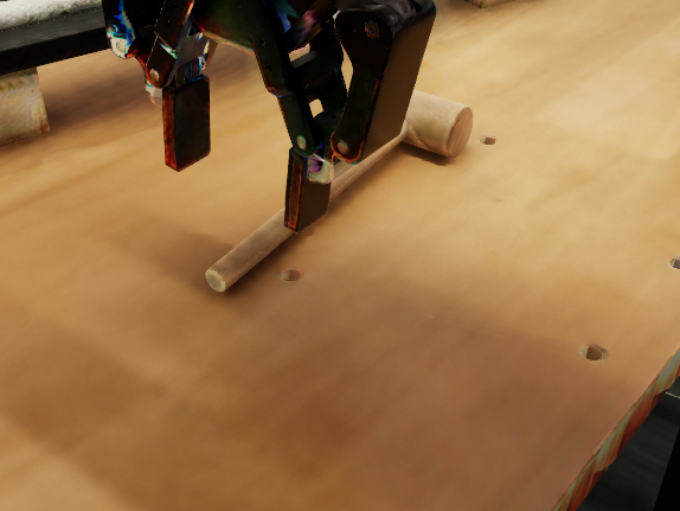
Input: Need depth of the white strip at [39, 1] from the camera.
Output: 499 mm
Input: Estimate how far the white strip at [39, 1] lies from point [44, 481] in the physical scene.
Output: 276 mm
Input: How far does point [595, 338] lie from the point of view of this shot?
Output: 390 mm
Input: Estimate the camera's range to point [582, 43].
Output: 633 mm
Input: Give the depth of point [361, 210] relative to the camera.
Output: 465 mm
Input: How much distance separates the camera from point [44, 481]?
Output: 325 mm
